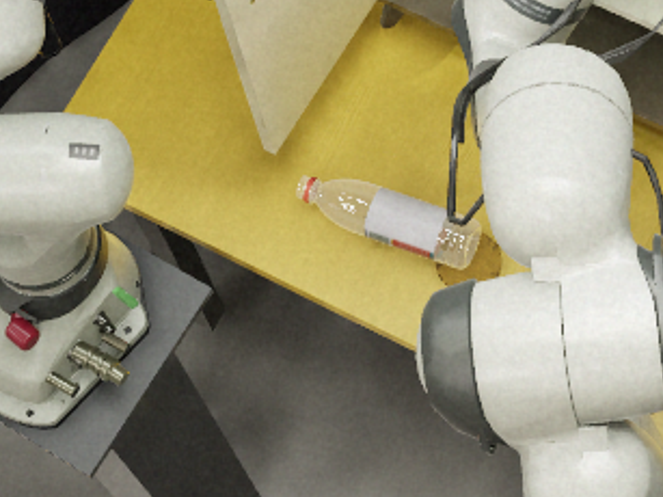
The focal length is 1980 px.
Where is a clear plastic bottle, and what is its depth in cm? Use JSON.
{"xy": [340, 202], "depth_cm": 232.2}
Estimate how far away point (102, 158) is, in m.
1.782
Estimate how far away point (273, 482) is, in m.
3.008
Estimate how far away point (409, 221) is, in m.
2.295
